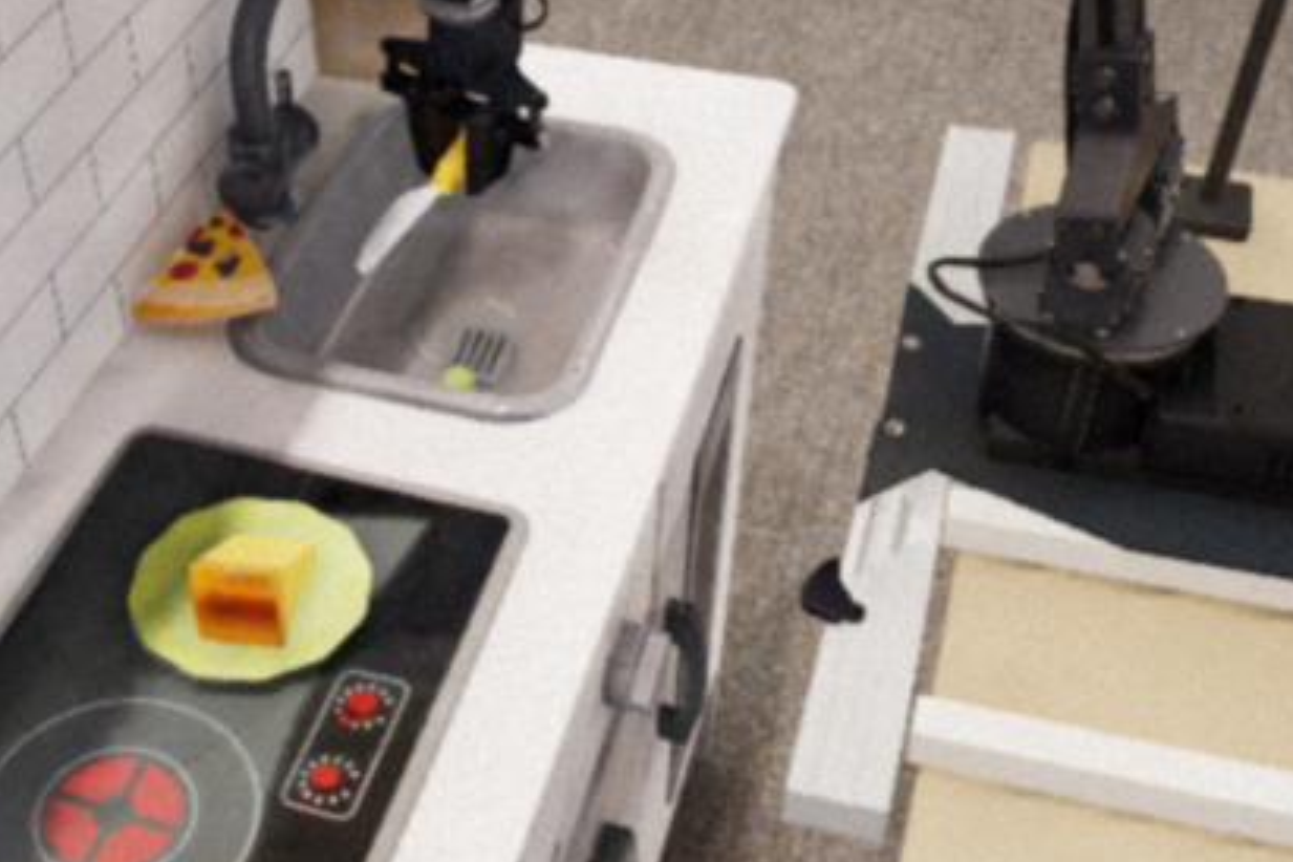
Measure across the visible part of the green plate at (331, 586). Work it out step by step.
True size ~ 9.7 cm
Opposite edges: (132, 588), (367, 588)
Size in pixels = 367 - 132 = 235 px
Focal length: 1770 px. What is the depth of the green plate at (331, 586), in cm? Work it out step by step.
Distance from the camera = focal length * true size / size in pixels = 1770 * 9.7 / 235 = 73.1 cm
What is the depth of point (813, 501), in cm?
153.5
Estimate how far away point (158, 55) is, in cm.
84.7
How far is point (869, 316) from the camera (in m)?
1.713
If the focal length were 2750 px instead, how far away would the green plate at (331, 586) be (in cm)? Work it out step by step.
Distance from the camera = focal length * true size / size in pixels = 2750 * 9.7 / 235 = 113.5 cm
